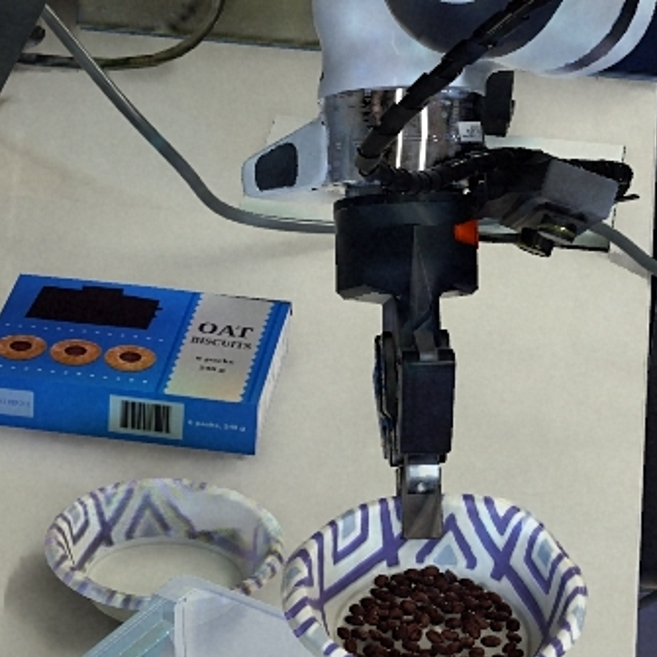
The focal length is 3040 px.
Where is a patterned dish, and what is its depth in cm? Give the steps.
Position in the image: (536, 583)
Edges: (280, 599), (587, 599)
Size in pixels = 587 − 280 = 307 px
Actual size ≈ 15.3 cm
Depth = focal length × actual size / size in pixels = 3040 × 15.3 / 307 = 151.5 cm
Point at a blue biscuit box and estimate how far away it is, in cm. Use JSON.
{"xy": [169, 361], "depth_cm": 208.7}
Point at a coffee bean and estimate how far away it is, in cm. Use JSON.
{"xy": [450, 599], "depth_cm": 155.4}
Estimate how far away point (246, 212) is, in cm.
229.5
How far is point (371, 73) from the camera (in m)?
1.544
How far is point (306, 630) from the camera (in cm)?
148.7
